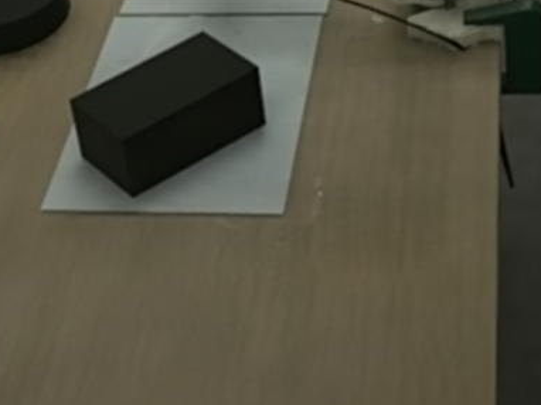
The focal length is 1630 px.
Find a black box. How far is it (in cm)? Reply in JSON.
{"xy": [129, 111], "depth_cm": 139.4}
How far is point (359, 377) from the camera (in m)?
1.187
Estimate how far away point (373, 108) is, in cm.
145.7
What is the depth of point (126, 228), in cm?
136.7
